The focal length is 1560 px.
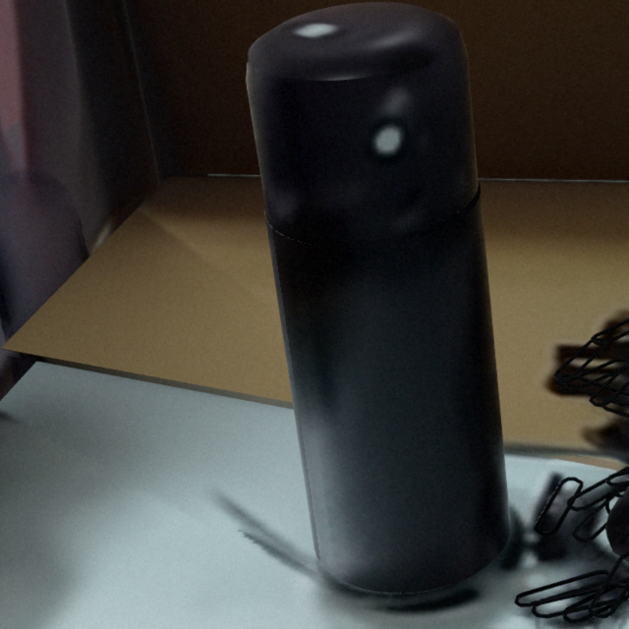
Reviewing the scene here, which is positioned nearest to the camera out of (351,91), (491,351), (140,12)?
(351,91)

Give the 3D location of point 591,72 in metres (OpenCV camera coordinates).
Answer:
(0.115, -0.101, 0.649)

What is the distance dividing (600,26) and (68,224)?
0.775 feet

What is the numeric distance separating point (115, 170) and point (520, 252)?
0.729 feet

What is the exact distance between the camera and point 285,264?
41.5 centimetres

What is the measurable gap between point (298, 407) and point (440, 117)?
99 millimetres

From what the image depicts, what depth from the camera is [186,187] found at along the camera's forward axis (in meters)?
0.720

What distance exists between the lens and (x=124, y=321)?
617 millimetres

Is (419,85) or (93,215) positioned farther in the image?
(93,215)

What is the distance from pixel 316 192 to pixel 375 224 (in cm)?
1.7

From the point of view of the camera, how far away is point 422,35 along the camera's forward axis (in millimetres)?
391

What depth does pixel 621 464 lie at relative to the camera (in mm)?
496

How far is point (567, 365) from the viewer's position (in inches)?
21.41

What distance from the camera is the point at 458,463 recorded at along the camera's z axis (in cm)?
43.8

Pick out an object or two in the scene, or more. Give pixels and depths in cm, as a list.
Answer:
- black thermos bottle (404, 326): 41.1 cm

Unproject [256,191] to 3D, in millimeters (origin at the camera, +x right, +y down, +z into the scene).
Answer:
(-27, -56, 707)

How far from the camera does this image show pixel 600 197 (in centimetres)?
65.9

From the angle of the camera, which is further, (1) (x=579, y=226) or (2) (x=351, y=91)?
(1) (x=579, y=226)
